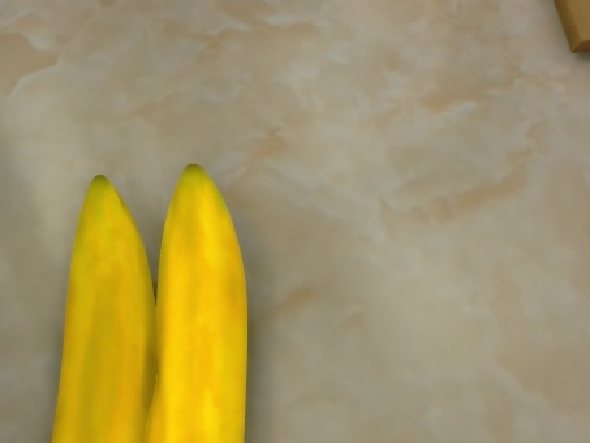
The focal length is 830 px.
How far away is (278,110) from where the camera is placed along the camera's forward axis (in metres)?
0.385

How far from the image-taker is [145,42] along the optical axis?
38.9 cm

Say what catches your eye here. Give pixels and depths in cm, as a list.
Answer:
- yellow bananas (125, 382): 30.0 cm

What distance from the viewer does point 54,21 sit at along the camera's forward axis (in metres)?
0.388

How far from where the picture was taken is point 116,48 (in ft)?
1.267

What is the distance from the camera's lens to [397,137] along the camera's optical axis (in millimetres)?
387

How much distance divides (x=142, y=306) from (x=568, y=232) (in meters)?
0.197

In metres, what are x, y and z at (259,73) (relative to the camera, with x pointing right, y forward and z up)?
(-0.017, 0.390, 0.070)

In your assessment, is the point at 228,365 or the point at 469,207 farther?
the point at 469,207

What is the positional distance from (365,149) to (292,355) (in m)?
0.103

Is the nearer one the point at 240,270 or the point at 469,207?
the point at 240,270

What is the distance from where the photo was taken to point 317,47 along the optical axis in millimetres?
399

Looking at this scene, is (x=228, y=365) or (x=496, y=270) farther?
(x=496, y=270)

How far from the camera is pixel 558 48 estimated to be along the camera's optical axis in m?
0.416

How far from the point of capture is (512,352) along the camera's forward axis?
0.355 metres

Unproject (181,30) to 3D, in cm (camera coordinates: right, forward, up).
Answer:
(-5.4, 39.4, 9.1)

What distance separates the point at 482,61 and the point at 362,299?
0.139 meters

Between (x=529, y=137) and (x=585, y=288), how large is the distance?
0.077 meters
